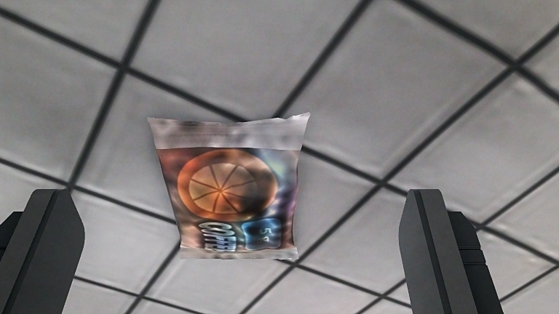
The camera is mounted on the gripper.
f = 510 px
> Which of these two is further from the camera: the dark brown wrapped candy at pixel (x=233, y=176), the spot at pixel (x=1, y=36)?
dark brown wrapped candy at pixel (x=233, y=176)
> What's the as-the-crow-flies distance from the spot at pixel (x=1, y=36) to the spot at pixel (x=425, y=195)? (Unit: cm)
10.5
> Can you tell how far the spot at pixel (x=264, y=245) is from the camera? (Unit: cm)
15.8
